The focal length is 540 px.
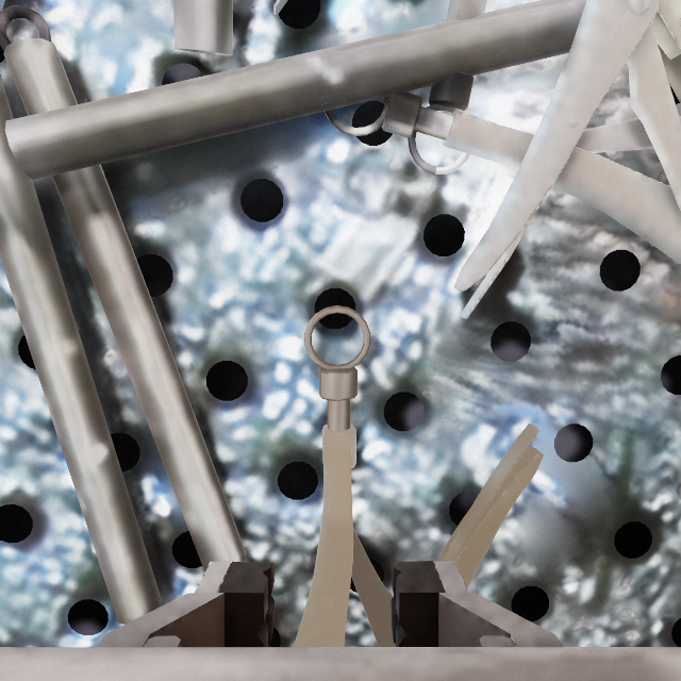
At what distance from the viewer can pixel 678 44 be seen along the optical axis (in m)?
0.19

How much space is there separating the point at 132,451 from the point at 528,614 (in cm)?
22.6

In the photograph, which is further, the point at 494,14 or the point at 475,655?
the point at 494,14

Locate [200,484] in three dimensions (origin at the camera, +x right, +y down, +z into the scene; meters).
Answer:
(-0.052, 0.054, 0.201)

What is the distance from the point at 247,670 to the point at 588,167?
0.614 ft

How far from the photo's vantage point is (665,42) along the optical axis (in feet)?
0.63

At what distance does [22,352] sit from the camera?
269 millimetres

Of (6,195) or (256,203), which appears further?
(256,203)

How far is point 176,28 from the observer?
18.1 cm

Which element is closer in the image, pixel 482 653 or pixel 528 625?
pixel 482 653

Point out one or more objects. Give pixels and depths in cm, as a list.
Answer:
- heaped pliers (449, 96): 18.8 cm
- locking pliers (331, 579): 20.7 cm

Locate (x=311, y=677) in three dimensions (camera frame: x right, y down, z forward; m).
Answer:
(-0.004, 0.044, 0.071)

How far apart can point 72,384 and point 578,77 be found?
0.20 meters

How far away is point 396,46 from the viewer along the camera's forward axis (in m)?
0.18

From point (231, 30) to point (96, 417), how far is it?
0.479 ft

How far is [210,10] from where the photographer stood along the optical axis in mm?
176

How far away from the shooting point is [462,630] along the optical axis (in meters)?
0.10

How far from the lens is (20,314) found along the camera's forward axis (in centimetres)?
18.9
